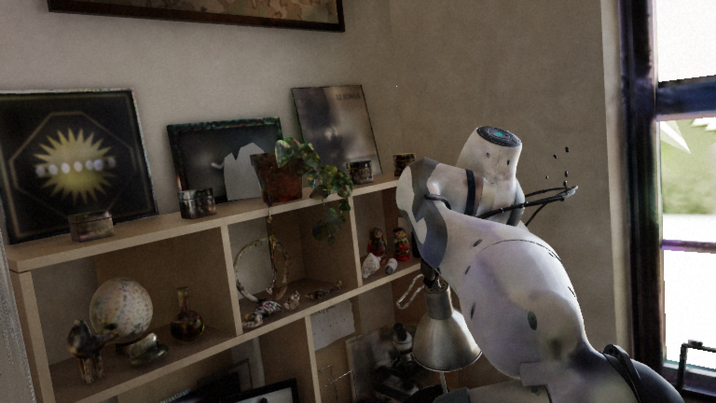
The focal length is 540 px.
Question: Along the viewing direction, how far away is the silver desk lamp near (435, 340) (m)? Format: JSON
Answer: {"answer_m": 1.06}

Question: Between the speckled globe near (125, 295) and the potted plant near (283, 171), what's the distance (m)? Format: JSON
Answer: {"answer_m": 0.45}

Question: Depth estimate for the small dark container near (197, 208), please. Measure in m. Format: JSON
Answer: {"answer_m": 1.20}

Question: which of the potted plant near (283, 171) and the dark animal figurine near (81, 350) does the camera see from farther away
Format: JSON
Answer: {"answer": "potted plant"}

